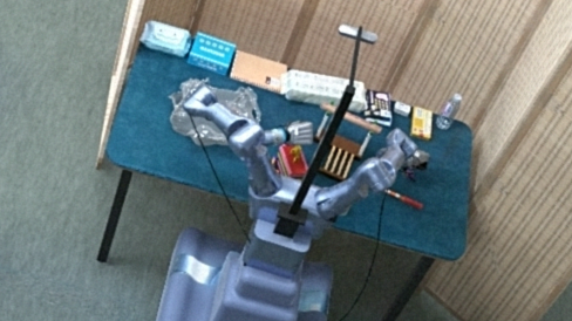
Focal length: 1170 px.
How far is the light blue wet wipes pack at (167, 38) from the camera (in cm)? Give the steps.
True size ≈ 18.9 cm
Edge pixels: (143, 32), (189, 45)
Size in the image = √((189 − 143)² + (45 − 32)²) = 48 px
Distance = focal length × true size ÷ size in the image = 1170 × 18.9 ÷ 48 = 460.7 cm
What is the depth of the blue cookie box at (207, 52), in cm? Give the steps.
True size ≈ 15.8 cm
Edge pixels: (192, 47), (230, 60)
Size in the image = √((230 − 192)² + (60 − 47)²) = 40 px
Distance = focal length × true size ÷ size in the image = 1170 × 15.8 ÷ 40 = 462.1 cm
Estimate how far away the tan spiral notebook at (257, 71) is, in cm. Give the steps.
True size ≈ 19.9 cm
Edge pixels: (233, 64), (281, 78)
Size in the image = √((281 − 233)² + (78 − 64)²) = 50 px
Distance = focal length × true size ÷ size in the image = 1170 × 19.9 ÷ 50 = 465.7 cm
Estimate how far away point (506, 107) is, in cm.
470.6
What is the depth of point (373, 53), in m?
5.448
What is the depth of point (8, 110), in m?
5.116
